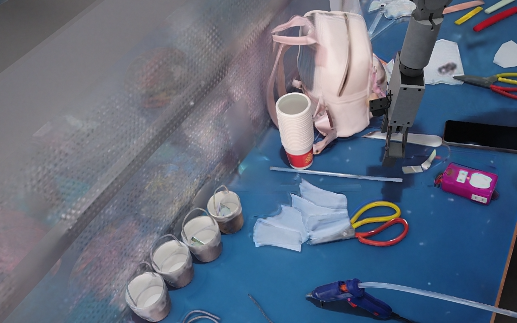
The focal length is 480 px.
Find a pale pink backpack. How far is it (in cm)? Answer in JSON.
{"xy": [339, 82], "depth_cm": 103.0}
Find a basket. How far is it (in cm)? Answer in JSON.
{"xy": [174, 258], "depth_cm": 96.4}
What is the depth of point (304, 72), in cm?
112.9
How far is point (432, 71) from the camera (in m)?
1.252
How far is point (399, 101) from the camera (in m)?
0.800
